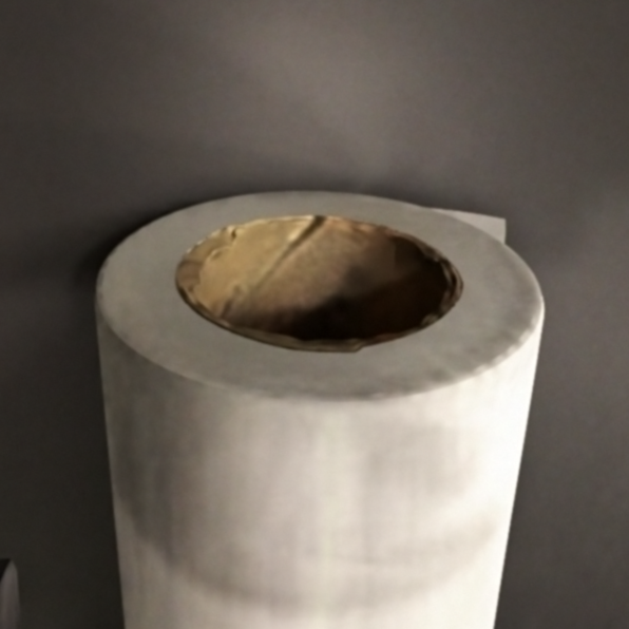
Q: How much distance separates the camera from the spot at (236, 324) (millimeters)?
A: 170mm
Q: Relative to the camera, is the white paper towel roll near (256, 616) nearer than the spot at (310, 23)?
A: yes
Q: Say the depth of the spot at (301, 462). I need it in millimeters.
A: 127mm
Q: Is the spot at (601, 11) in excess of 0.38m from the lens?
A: no
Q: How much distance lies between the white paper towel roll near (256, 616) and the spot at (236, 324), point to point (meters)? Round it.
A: 0.05m
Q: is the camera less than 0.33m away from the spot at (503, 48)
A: yes
